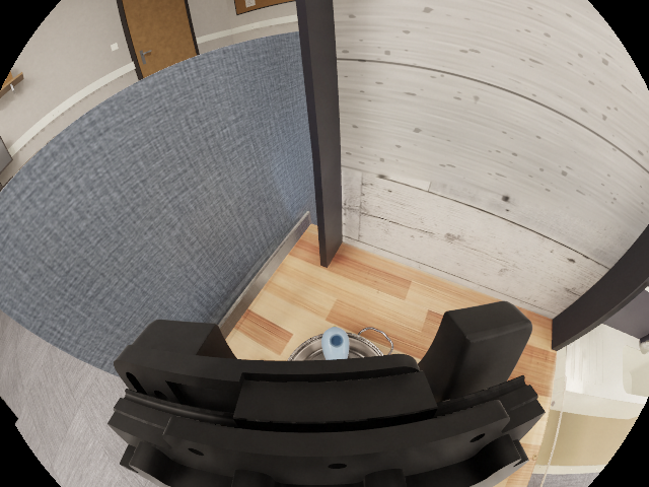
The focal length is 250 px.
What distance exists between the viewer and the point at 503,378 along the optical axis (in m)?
0.04

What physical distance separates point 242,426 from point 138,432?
0.070 feet

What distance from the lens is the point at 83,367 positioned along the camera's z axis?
2.147 ft

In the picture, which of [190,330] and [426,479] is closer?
[426,479]

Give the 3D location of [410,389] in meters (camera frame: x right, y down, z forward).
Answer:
(0.013, 0.022, 0.031)

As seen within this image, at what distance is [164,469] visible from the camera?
0.077ft

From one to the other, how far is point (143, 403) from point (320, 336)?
20.4cm

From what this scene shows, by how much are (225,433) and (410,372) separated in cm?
2.9

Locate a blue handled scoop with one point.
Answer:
(340, 350)

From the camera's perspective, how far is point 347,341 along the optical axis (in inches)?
8.16

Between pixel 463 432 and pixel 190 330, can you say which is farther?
pixel 190 330

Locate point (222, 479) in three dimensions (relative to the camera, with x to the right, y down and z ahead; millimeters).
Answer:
(-17, 40, 26)

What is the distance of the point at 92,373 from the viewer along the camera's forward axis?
25.39 inches

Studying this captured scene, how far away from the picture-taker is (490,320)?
0.04 metres

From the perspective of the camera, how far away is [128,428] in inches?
0.99

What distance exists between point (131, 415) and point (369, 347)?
0.706ft

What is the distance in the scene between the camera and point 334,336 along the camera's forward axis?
214 millimetres
